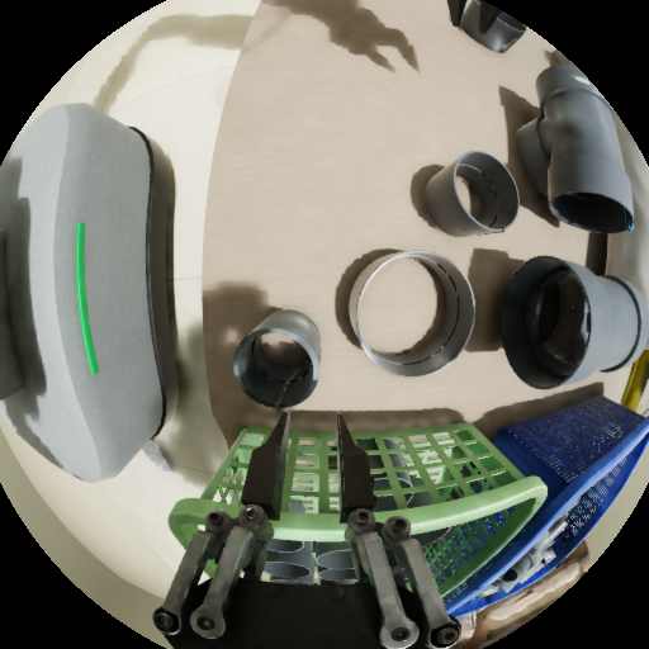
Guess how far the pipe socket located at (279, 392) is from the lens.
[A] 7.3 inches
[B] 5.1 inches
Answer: A
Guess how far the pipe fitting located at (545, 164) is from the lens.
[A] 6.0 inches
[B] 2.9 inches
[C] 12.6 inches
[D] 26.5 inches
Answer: A
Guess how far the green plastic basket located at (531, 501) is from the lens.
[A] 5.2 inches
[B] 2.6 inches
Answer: A
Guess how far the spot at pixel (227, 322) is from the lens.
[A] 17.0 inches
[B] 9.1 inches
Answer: B
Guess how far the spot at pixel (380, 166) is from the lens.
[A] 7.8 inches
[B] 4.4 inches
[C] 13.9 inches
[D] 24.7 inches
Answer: A
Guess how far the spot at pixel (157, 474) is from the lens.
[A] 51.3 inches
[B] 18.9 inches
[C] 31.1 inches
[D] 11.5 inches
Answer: B
